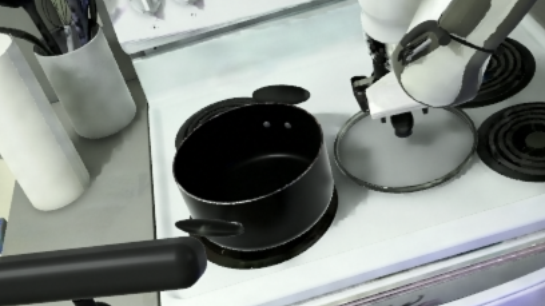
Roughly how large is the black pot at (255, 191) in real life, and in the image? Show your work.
Physical size ~ 23.0 cm
Edge pixels: (177, 187), (327, 153)
Size in the image = sqrt((327 - 177)**2 + (187 - 153)**2) = 154 px
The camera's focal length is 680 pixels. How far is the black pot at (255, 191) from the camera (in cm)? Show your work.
Depth = focal length * physical size / size in the image = 680 * 23.0 / 154 = 101.6 cm
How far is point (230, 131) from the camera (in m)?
1.087
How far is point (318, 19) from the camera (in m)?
1.316
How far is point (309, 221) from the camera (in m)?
0.965
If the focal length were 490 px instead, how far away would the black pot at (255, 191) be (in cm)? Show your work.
Depth = focal length * physical size / size in the image = 490 * 23.0 / 154 = 73.2 cm
